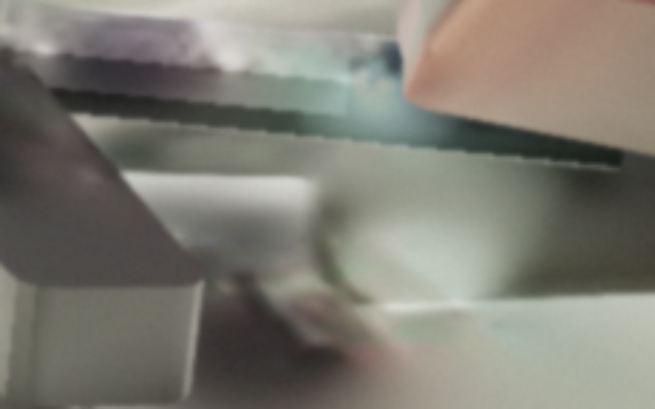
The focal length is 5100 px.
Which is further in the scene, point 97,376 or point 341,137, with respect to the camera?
point 341,137

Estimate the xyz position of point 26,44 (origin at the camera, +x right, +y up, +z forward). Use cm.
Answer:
(-3.2, 1.7, 53.7)

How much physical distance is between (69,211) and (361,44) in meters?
0.046

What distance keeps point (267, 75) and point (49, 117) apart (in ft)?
0.085

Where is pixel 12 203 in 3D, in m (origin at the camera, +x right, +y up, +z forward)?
(-0.032, 0.000, 0.512)

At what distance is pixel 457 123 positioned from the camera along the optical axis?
54.0 cm

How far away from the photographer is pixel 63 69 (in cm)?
53.7

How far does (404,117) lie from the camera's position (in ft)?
1.772

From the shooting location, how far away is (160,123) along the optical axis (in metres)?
0.543

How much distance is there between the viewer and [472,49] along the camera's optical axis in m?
0.512

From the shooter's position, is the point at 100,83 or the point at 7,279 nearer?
the point at 7,279

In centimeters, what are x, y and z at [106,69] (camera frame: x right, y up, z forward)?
(-2.3, 1.4, 53.8)

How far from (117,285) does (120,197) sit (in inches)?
0.65

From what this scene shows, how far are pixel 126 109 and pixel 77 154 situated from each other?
0.066 feet

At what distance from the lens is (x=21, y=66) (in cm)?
53.5

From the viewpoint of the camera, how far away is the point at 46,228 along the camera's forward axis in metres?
0.508

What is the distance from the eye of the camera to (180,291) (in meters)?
0.502

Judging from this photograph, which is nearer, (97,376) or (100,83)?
(97,376)

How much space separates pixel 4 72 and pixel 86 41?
0.010 meters

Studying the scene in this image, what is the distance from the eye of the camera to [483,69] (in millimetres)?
515
